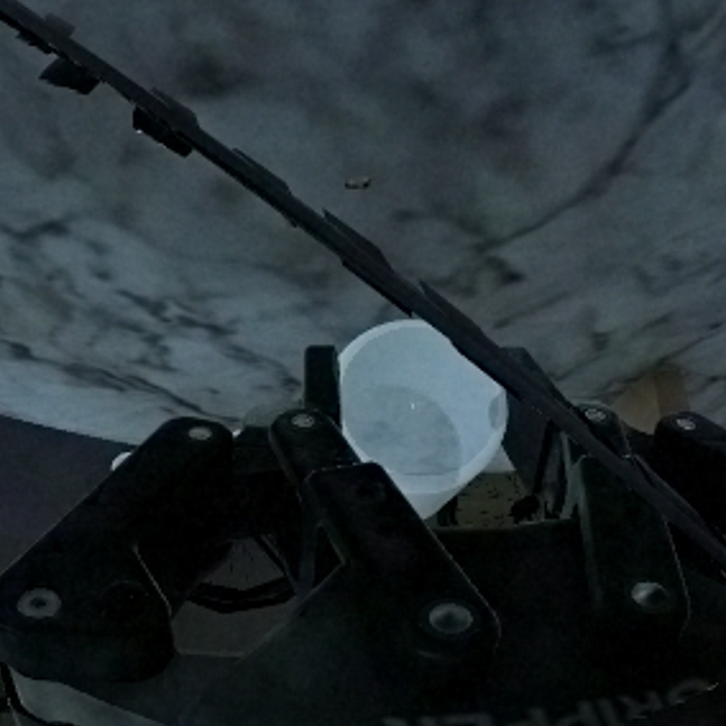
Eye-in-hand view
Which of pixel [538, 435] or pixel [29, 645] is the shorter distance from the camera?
pixel [29, 645]
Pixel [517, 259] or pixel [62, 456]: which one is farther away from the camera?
pixel [62, 456]
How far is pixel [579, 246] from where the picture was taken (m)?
0.15 m
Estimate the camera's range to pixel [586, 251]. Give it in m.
0.16 m
